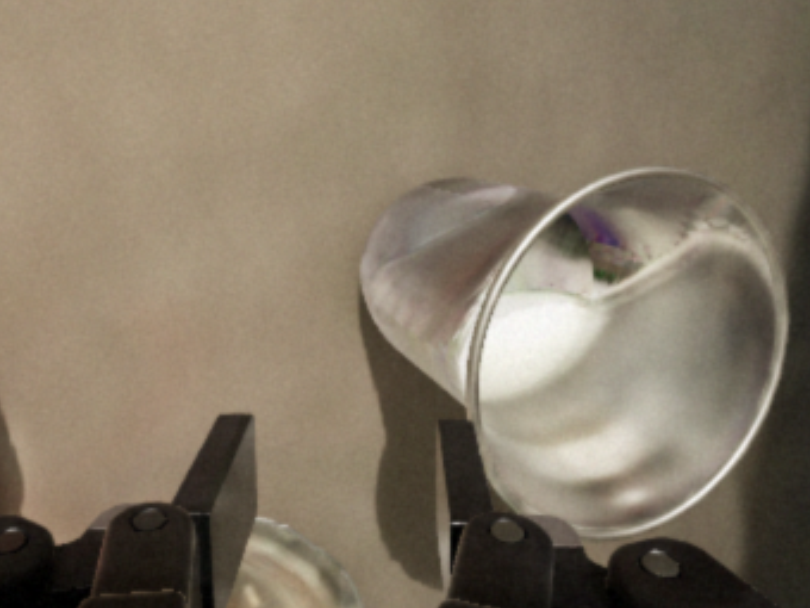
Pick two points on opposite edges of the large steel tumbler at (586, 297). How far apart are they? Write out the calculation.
Real span ≈ 12.2 cm
Opposite edges: (505, 184), (720, 483)
Span in pixels = √((720 − 505)² + (483 − 184)²) = 368 px
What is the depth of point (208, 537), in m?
0.122
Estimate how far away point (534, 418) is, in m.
0.303
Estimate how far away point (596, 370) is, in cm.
31.3
